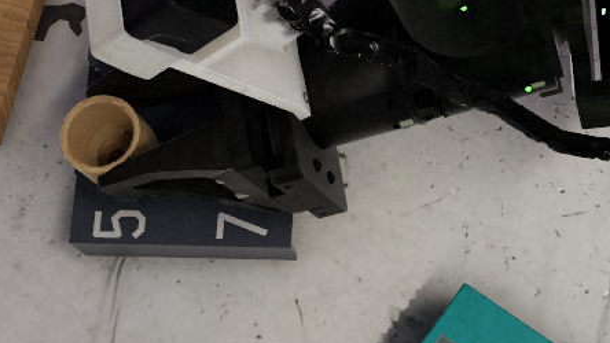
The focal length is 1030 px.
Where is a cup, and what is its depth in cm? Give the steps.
Location: (84, 137)
Edge pixels: (65, 157), (136, 112)
Size in pixels = √((136 - 65)² + (157 - 112)²) = 84 px
True size ≈ 3.7 cm
Distance = focal length · true size / size in pixels = 1030 · 3.7 / 84 = 45.4 cm
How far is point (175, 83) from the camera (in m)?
0.475
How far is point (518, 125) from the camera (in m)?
0.402
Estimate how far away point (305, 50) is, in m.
0.418
